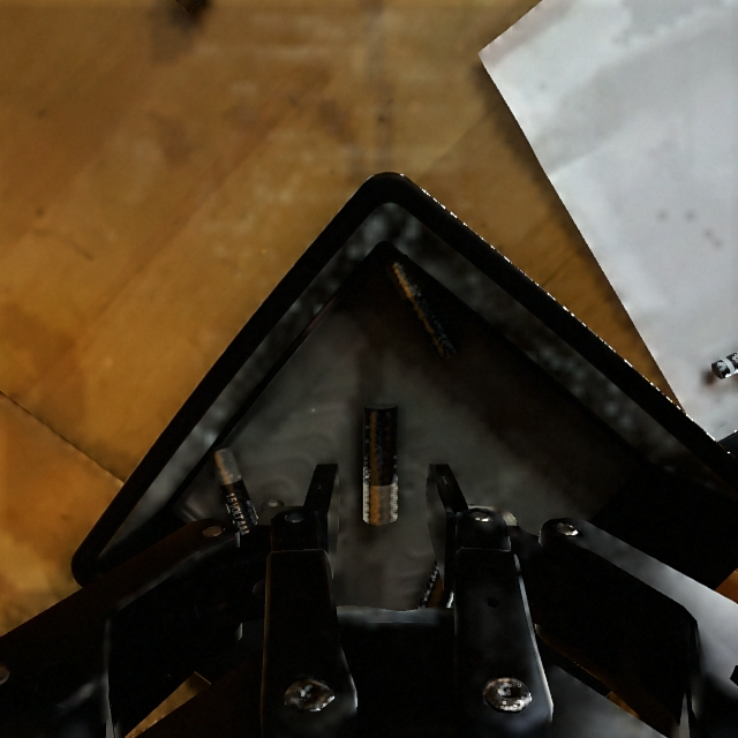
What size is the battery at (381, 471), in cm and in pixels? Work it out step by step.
Actual size ≈ 4.8 cm
Endpoints: (381, 403), (381, 524)
Size in the image = 524 - 403 = 121 px
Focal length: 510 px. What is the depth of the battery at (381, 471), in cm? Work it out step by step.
Depth = focal length × actual size / size in the image = 510 × 4.8 / 121 = 20.2 cm
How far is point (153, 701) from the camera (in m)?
0.099
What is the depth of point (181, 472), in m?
0.197
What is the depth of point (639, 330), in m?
0.216
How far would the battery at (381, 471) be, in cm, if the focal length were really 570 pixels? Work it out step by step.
Depth = focal length × actual size / size in the image = 570 × 4.8 / 121 = 22.6 cm
